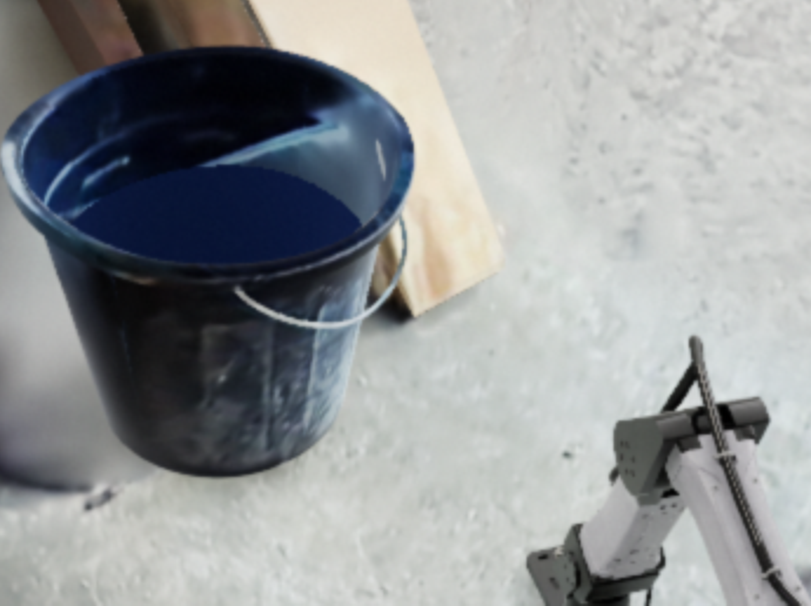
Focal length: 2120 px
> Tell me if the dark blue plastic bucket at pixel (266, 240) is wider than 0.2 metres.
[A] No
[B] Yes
B
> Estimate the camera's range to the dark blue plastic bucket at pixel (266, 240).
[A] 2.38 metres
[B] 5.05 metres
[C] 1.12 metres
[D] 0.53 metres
A
